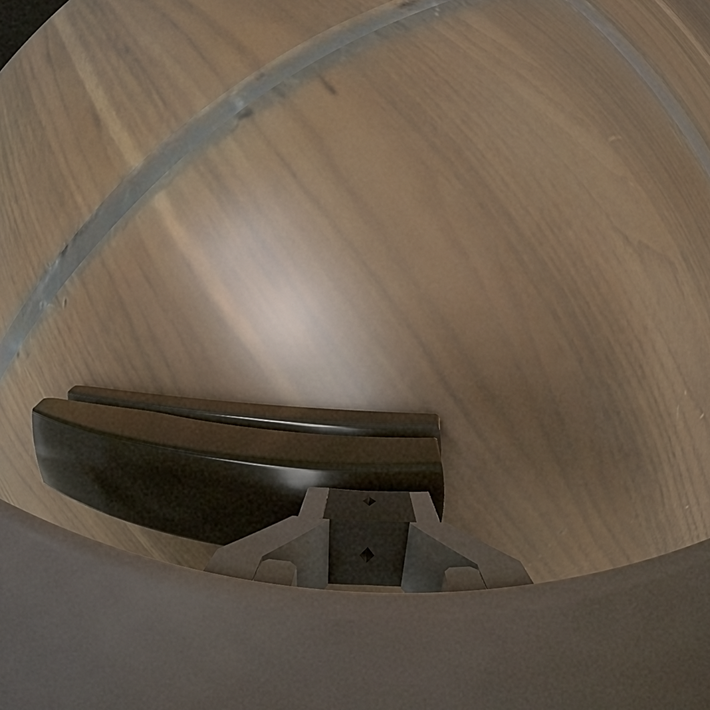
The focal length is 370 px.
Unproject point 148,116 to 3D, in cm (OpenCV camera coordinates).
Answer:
(-9.3, -10.7, 12.2)

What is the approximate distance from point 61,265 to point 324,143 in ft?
0.43

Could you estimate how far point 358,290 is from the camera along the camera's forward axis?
0.417 feet

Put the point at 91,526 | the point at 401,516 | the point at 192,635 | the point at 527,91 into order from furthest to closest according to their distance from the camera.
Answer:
the point at 91,526, the point at 527,91, the point at 401,516, the point at 192,635

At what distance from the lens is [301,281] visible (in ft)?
0.42

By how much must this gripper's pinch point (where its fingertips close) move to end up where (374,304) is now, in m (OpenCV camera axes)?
(0.004, -0.058, 0.039)

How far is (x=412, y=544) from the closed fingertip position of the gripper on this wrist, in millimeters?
23

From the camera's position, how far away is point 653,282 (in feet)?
0.40

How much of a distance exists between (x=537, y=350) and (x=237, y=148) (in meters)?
0.14

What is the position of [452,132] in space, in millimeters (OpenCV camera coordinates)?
(37, -85, 120)

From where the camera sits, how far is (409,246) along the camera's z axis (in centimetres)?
12.5

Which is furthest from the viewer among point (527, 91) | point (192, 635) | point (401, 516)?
point (527, 91)

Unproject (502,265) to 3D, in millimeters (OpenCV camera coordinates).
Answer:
(54, -33, 125)

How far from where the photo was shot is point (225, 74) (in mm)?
120

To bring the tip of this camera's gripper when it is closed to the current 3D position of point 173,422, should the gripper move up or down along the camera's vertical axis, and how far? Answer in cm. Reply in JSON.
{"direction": "up", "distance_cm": 1.9}

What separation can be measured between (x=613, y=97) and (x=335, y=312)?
6.70 inches

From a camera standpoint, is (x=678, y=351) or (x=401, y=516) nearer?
(x=401, y=516)

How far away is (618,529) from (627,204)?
151mm

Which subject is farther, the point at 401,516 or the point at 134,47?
the point at 134,47

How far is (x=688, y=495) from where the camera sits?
5.14 inches

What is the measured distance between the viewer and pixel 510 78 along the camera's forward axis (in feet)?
0.38

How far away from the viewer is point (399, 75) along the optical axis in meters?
0.12

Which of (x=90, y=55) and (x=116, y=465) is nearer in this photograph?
(x=116, y=465)

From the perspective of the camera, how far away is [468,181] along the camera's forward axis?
0.12m

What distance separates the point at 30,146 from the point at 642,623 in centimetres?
27.7

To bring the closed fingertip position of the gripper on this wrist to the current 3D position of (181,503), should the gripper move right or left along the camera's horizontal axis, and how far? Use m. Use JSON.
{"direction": "left", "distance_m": 0.051}

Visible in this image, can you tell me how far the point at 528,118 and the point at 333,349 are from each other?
125 millimetres
